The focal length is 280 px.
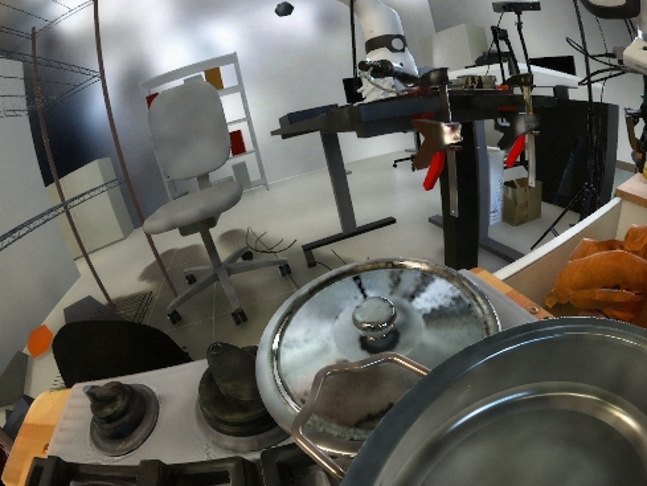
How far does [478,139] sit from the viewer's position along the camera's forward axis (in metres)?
1.031

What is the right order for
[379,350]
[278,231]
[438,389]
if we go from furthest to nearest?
1. [278,231]
2. [379,350]
3. [438,389]

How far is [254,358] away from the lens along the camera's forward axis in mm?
110

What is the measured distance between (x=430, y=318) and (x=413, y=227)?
1587mm

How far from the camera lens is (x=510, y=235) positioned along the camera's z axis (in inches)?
49.72

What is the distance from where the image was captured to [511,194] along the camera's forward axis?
1285mm

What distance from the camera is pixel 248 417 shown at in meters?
0.091

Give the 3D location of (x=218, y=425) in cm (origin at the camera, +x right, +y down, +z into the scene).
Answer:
(-4.3, 7.5, 9.2)

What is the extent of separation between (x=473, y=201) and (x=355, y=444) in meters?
0.655

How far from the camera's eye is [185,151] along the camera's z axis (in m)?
1.337

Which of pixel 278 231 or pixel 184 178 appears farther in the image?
pixel 278 231

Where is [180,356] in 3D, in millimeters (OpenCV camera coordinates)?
(-334, 266, 556)

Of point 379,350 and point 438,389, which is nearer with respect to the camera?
point 438,389

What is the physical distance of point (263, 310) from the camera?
3.825 feet

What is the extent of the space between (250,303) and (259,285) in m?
0.151

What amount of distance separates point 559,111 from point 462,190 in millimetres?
1453

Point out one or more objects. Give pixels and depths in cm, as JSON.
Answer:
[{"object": "stove knob", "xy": [117, 404], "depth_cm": 9.4}, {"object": "light stand", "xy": [590, 130], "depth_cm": 55.0}]

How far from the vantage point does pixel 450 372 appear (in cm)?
5.4
